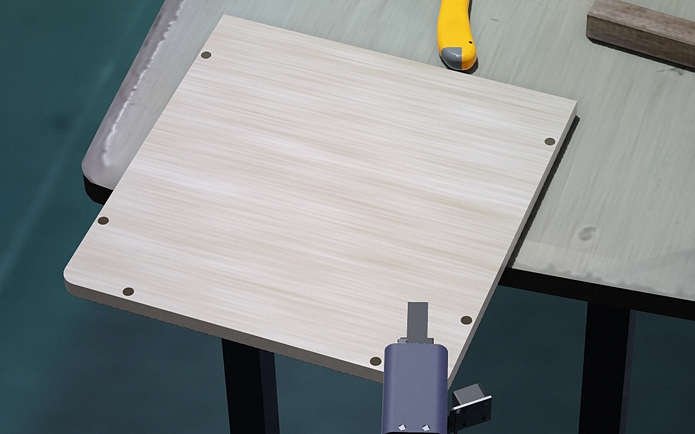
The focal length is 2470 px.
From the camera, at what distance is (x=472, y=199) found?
214.4 centimetres

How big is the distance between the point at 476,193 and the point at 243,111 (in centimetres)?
23.3

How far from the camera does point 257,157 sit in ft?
7.173

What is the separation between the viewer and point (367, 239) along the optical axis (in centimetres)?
211.5

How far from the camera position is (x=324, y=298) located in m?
2.070

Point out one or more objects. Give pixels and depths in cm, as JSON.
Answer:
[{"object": "pale square wooden board", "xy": [259, 215], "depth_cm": 213.8}, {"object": "utility knife", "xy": [456, 51], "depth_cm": 227.5}, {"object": "brown wooden block", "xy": [611, 19], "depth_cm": 228.3}]

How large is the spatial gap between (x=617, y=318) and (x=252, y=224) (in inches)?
14.76

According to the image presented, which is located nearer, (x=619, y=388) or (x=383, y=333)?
(x=383, y=333)

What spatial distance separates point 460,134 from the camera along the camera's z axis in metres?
2.200

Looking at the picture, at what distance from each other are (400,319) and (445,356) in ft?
0.831

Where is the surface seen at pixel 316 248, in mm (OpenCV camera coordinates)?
(-26, 27, 2109)

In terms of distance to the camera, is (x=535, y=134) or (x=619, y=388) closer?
(x=535, y=134)

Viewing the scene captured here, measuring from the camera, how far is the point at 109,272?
2.096m

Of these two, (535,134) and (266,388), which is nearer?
(535,134)

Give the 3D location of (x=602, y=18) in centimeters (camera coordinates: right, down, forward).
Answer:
(23.6, -18.4, 228.4)

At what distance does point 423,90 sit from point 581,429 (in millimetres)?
400

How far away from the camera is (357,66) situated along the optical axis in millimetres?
2264

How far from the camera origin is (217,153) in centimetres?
219.1
